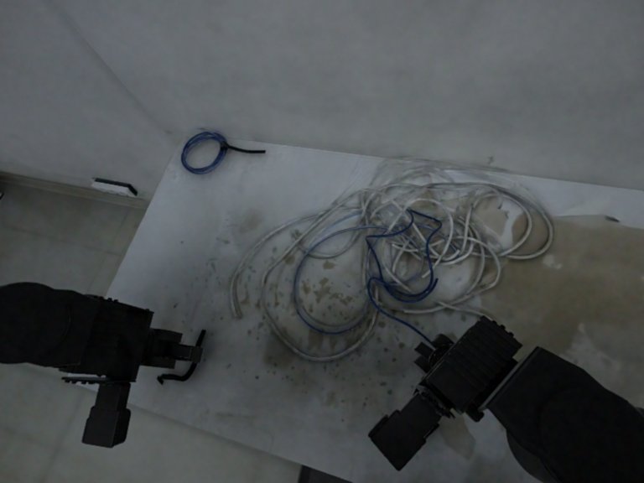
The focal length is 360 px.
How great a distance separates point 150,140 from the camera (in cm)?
108.1

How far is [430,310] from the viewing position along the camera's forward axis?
24.66 inches

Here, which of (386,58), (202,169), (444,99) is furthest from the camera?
(202,169)

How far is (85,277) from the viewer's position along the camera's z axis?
163.3 centimetres

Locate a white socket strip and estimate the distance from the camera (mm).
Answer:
(126,189), 1473 mm

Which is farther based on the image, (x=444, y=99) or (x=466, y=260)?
(x=466, y=260)

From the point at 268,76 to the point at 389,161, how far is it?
0.302 m

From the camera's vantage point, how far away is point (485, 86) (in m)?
0.550

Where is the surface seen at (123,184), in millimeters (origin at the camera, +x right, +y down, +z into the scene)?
(-829, -240, 1486)

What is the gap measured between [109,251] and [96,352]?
1.451m

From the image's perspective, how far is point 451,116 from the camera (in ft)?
2.046

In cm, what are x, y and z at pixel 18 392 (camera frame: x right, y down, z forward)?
(-125.5, 62.3, 147.2)

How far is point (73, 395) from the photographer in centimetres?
142.9

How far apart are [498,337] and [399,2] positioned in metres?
0.429

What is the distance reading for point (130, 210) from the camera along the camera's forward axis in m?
1.736

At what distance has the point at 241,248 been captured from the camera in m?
0.751

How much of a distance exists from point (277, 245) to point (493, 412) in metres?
0.535

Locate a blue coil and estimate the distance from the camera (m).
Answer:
(224, 142), 0.838 m

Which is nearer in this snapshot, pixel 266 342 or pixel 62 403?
pixel 266 342
